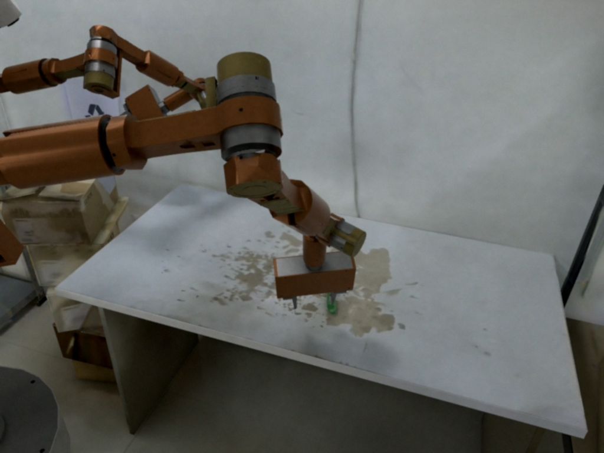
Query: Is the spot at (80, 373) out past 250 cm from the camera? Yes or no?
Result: No.
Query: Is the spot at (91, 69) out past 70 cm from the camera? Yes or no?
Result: Yes.
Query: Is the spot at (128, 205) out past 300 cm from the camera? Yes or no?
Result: No.
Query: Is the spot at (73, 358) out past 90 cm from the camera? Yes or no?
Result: Yes.
